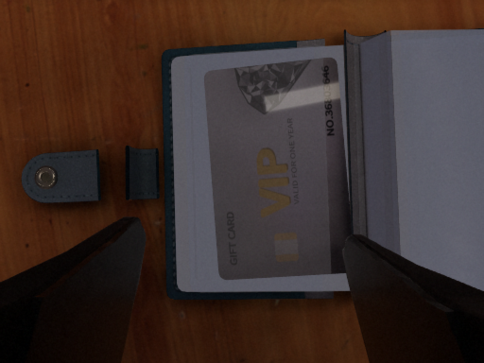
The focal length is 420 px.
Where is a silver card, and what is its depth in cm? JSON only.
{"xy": [332, 123], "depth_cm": 16.7}
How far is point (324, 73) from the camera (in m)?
0.168
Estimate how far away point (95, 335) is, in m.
0.107
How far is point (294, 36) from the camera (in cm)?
17.5
